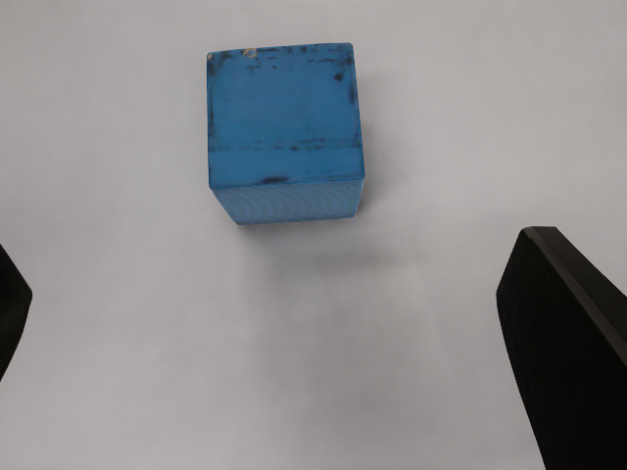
Compute the depth of the surface at (583, 81) in camera coordinates.
21.2cm.

Is the blue block near (305, 143) further away from the camera than the surface at (45, 297)? Write 1 for yes and 0 for no.
0

In this picture, how far from the camera is the surface at (384, 8)?
22.2cm.

